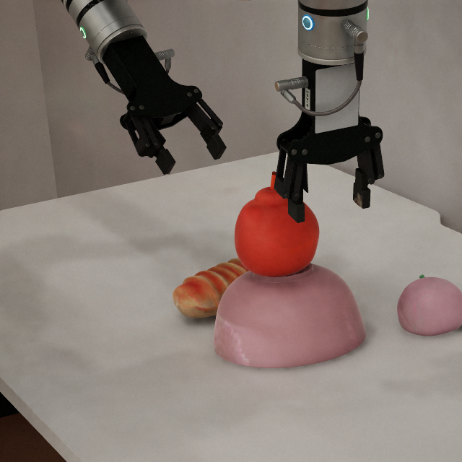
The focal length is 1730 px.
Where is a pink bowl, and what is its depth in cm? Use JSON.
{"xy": [305, 300], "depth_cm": 161.4}
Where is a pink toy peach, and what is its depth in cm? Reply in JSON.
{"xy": [444, 304], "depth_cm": 164.3}
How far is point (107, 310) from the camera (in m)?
1.819
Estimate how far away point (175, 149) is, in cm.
279.8
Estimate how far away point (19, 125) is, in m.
3.393
